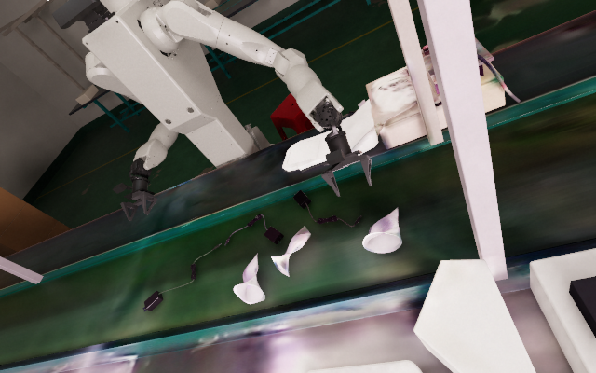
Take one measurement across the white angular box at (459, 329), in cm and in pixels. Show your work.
Real size ≈ 15.3 cm
Opposite edges: (424, 345), (506, 308)
Size in pixels = √((506 − 424)² + (345 − 308)²) = 90 px
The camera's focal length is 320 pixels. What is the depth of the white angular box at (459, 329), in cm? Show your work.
Depth = focal length × real size ÷ size in pixels = 320 × 15.3 ÷ 90 = 54.4 cm
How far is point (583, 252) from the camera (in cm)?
54.1
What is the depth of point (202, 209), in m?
1.385
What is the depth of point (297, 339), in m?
0.805
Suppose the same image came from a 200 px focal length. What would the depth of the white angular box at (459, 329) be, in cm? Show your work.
Depth = focal length × real size ÷ size in pixels = 200 × 15.3 ÷ 90 = 34.0 cm
